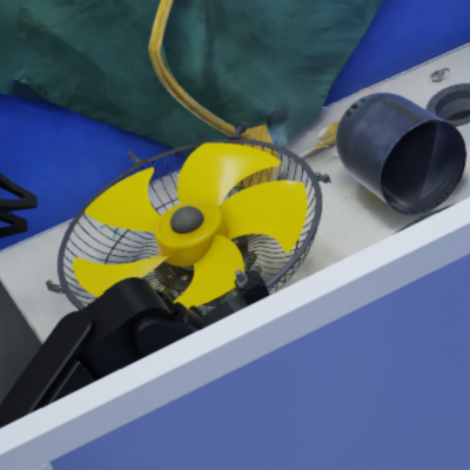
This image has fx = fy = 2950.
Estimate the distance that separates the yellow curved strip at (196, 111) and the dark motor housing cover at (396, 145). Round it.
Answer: around 0.2 m
